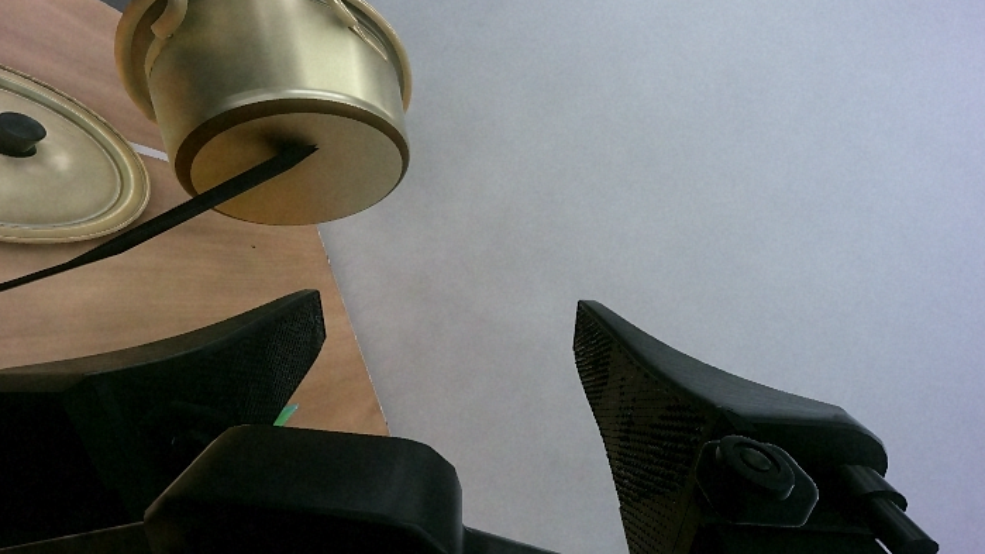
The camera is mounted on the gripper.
Q: What's the remaining forward stroke to the gold pot at (x=220, y=95)? Measure in m.
A: 0.056 m.
Q: What's the fingertip-to-target distance if the target is the gold pot lid at (x=54, y=152)? Measure in m.
A: 0.377 m.
Q: what's the side-to-side gap from the fingers to the gold pot at (x=220, y=95)
Measure in m.
A: 0.106 m to the left.
Q: How far does the spot at (x=508, y=212) sit from the gripper fingertips? Measure in m.
A: 0.284 m.
Q: What's the range from the camera to the spot at (x=905, y=386)? Measure in m.
A: 0.246 m.
Q: To get the tool pointing straight at the spot at (x=905, y=386), which way do I go and by how much? Measure in m.
A: 0.320 m to the right, 0.116 m down.
Q: To center the gripper's aim on the gold pot at (x=220, y=95), which vertical direction in the camera picture?
A: Up.
